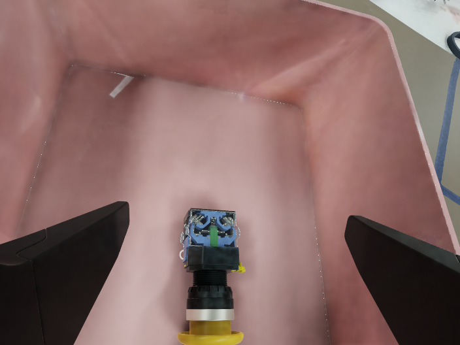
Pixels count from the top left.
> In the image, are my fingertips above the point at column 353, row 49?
no
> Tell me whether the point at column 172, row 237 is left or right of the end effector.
left
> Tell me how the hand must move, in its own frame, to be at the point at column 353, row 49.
right by 3.8 in, then up by 3.0 in, then forward by 5.3 in
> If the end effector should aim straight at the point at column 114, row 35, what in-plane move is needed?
left by 3.4 in, then up by 3.4 in
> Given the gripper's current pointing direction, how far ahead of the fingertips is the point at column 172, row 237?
2.9 in
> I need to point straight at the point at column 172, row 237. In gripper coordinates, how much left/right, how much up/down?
left by 1.5 in, then down by 2.2 in
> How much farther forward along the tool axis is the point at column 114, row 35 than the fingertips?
5.0 in
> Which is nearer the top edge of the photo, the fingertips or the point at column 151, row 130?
the point at column 151, row 130
